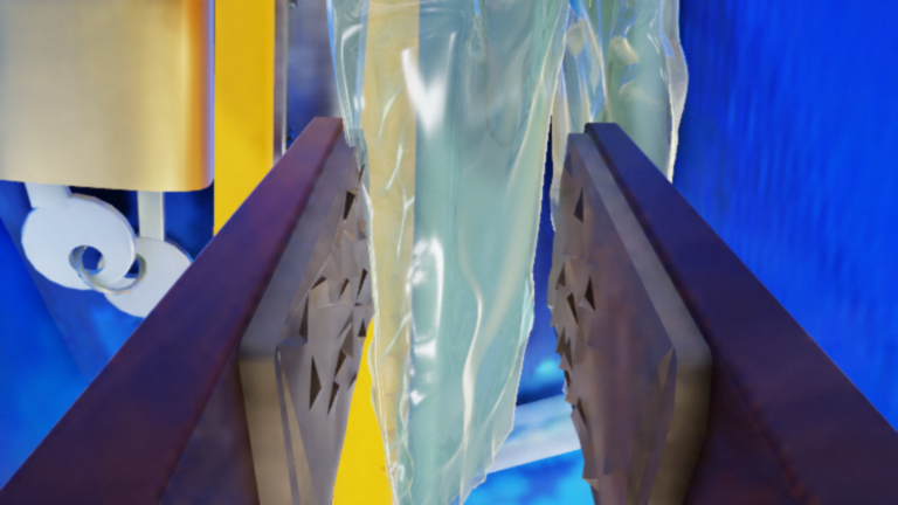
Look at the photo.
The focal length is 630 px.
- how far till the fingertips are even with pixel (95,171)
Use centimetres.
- 1.6 cm ahead.
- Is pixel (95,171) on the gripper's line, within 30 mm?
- no
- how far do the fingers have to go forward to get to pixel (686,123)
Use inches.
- Estimated 0.5 in.
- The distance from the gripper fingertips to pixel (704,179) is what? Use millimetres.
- Looks like 31 mm.
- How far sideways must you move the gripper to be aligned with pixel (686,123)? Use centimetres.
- About 2.8 cm to the right, I think.
